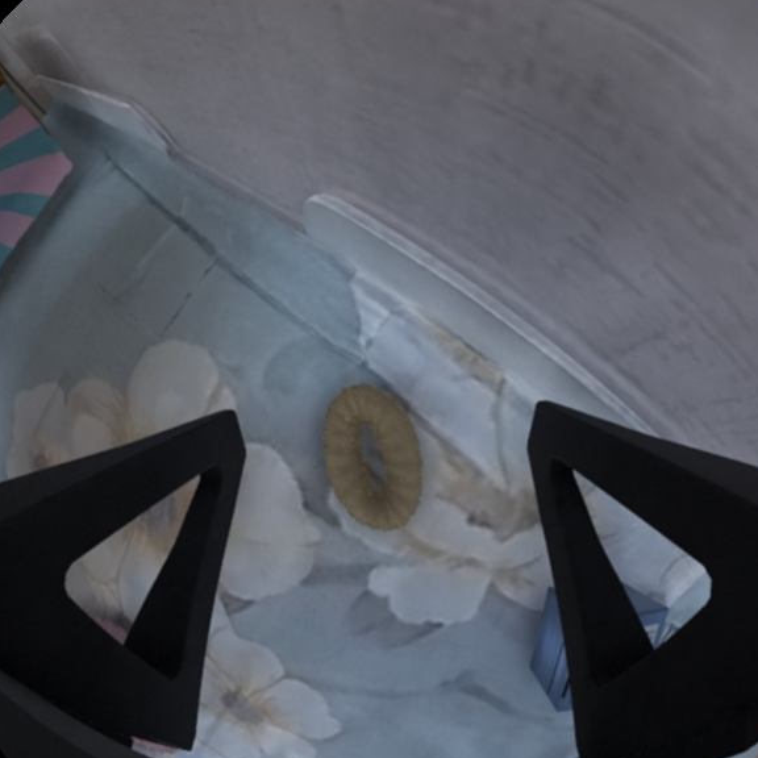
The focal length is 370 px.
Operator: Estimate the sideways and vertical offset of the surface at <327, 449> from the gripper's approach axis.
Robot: 1.9 centimetres to the left and 2.1 centimetres down
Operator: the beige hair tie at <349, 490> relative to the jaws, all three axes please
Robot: 1.1 centimetres to the left, 2.9 centimetres down and 0.9 centimetres forward
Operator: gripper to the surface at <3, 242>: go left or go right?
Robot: left
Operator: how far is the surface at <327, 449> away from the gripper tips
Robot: 3.4 centimetres
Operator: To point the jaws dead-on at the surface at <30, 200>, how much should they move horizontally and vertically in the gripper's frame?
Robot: 21.8 centimetres to the left and 8.9 centimetres up
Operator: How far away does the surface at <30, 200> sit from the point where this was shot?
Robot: 12.4 centimetres
